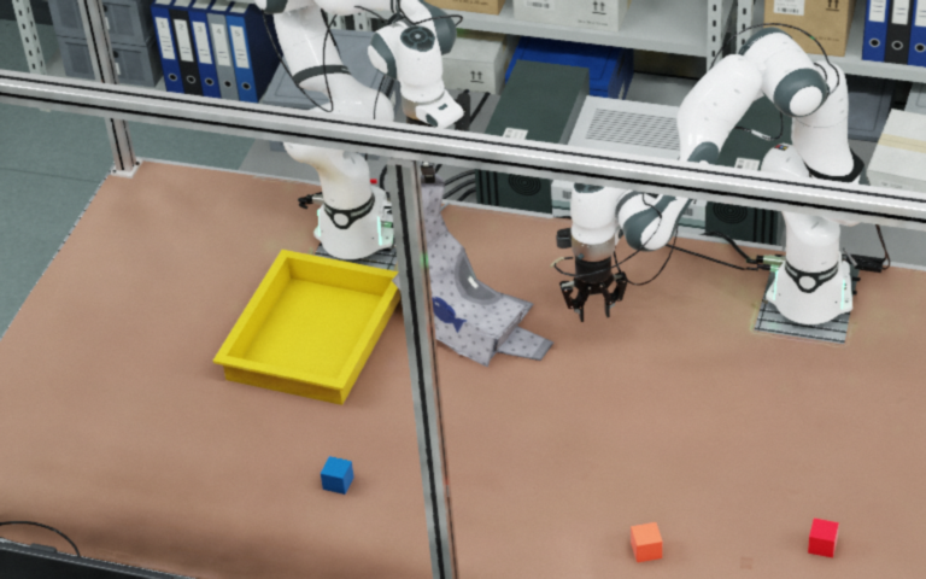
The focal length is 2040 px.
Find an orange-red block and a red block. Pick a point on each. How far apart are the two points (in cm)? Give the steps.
Orange-red block: at (645, 547), depth ≈ 396.1 cm
Red block: at (826, 542), depth ≈ 394.1 cm
Offset in the image plane ≈ 34.7 cm
Depth offset = 396.1 − 394.1 = 2.0 cm
Straight-line distance = √(offset in the image plane² + depth offset²) = √(34.7² + 2.0²) = 34.8 cm
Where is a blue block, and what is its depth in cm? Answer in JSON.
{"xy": [343, 472], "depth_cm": 414.7}
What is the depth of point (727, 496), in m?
4.102
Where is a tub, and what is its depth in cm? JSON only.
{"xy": [308, 302], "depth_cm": 460.0}
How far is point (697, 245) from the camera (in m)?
4.667
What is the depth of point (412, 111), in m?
4.099
